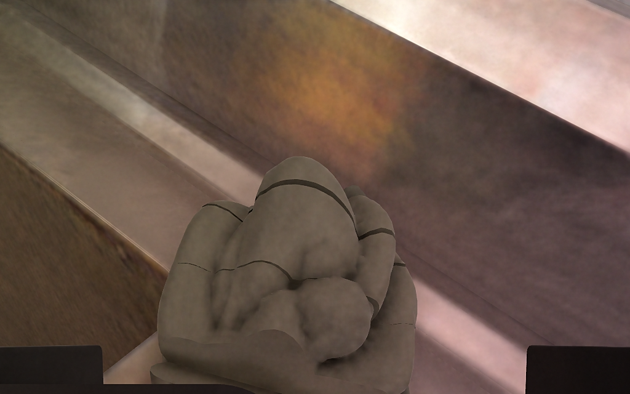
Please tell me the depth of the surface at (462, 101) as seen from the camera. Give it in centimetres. 19.1 cm.
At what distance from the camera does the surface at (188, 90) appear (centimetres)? 26.0 cm.
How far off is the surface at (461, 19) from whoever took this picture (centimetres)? 18.8 cm.
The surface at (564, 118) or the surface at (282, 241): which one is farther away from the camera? The surface at (564, 118).
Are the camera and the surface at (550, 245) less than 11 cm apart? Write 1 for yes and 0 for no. 0
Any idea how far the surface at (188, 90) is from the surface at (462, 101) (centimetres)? 14.9 cm.
